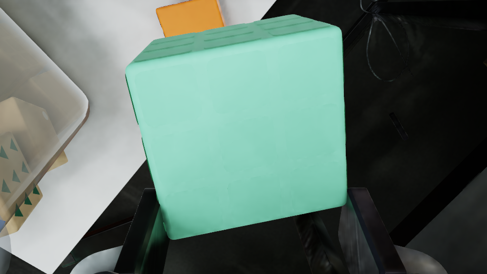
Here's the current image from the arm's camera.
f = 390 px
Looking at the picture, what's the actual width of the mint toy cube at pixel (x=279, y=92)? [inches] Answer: 2.3in
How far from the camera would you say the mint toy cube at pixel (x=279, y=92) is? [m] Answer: 0.110m
